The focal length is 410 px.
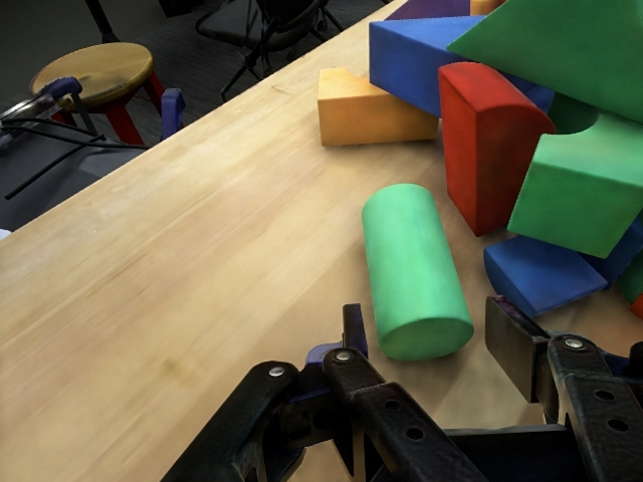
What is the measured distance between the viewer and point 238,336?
0.617 ft

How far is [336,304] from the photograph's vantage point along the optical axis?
0.639 ft

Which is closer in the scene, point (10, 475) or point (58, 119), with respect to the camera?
point (10, 475)

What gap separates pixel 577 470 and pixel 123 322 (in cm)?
19.0

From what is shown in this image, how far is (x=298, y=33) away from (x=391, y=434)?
1867 millimetres

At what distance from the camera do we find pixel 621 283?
0.184m

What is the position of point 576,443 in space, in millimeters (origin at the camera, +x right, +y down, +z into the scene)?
(50, 40, 79)

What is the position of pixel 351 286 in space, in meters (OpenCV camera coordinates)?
(0.015, 0.023, 0.201)

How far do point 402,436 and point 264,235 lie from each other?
0.541ft

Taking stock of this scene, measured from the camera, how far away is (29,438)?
0.544ft

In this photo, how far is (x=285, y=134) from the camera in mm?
291

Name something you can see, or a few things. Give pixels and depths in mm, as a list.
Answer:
- green cylinder block [407,229]: 174 mm
- orange block [356,122]: 260 mm

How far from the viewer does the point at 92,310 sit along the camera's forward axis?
20.5cm

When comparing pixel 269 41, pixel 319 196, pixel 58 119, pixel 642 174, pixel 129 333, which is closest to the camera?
pixel 642 174

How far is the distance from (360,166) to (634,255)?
5.91 inches

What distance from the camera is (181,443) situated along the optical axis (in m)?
0.159

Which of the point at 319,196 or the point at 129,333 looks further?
the point at 319,196

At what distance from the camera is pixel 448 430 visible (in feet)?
0.285
